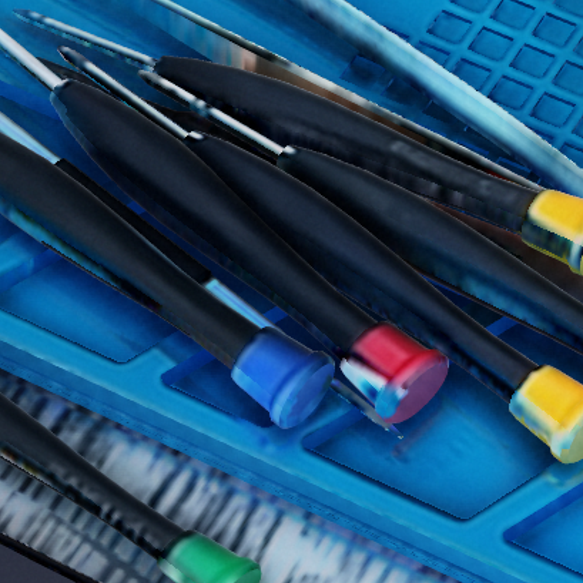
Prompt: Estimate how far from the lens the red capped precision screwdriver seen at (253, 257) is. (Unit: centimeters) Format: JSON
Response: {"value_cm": 53}

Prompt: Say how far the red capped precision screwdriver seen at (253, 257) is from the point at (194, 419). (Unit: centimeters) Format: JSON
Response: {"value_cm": 3}

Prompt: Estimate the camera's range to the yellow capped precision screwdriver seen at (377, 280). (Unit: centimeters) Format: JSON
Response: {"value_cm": 53}

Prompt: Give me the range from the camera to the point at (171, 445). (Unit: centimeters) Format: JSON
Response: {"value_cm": 53}

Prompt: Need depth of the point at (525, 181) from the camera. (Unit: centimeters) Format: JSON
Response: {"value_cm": 55}

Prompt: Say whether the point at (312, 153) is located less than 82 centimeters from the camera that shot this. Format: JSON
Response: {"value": true}

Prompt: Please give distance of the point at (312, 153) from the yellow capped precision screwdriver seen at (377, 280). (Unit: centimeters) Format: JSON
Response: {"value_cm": 3}

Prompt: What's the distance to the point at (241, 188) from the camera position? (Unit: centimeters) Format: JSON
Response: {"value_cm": 54}

